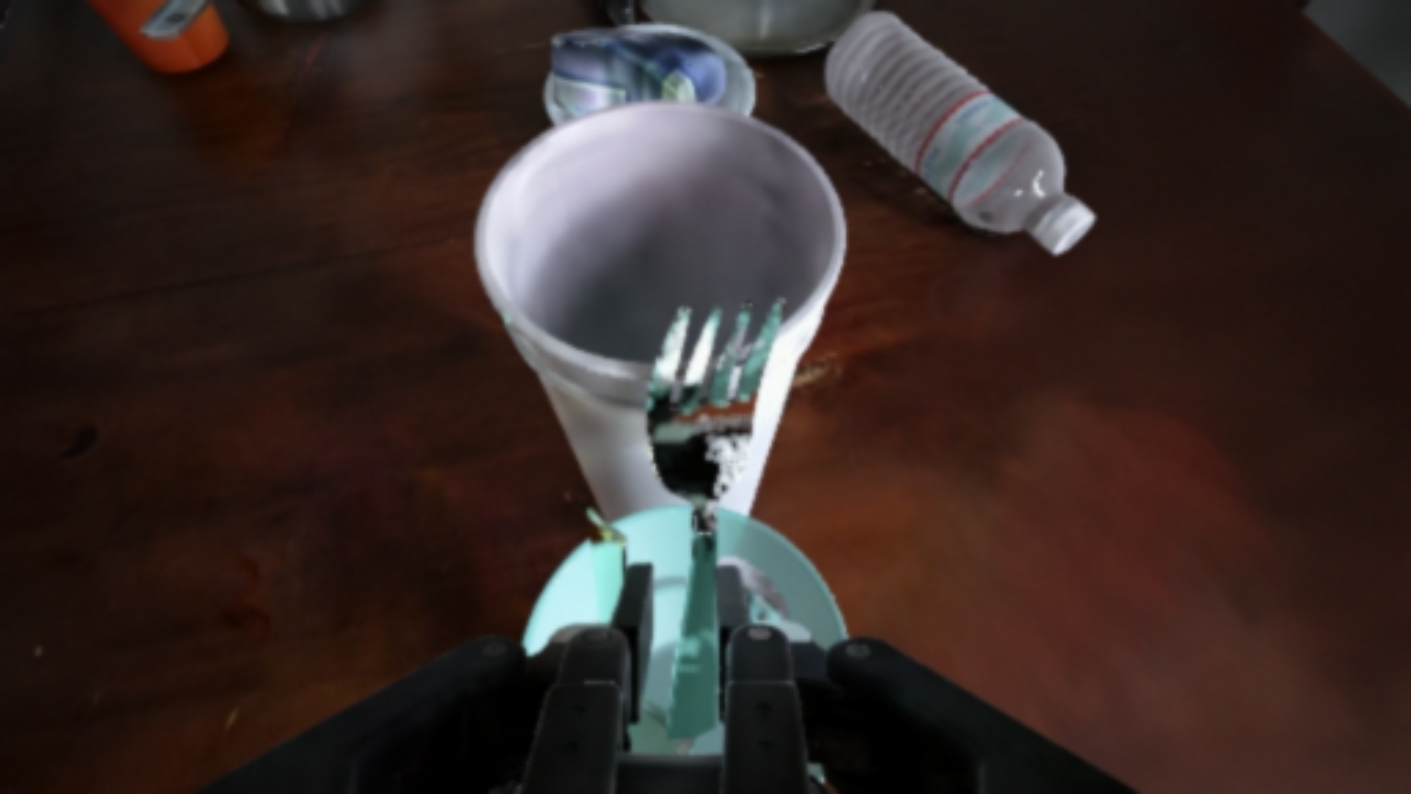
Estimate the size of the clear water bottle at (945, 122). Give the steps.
Physical span ~ 17.2 cm
Edges: (846, 33), (1047, 214)
Span in the image = sqrt((1047 - 846)**2 + (214 - 33)**2) = 270 px
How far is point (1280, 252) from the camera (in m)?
0.44
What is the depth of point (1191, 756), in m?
0.30
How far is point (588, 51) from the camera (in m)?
0.41
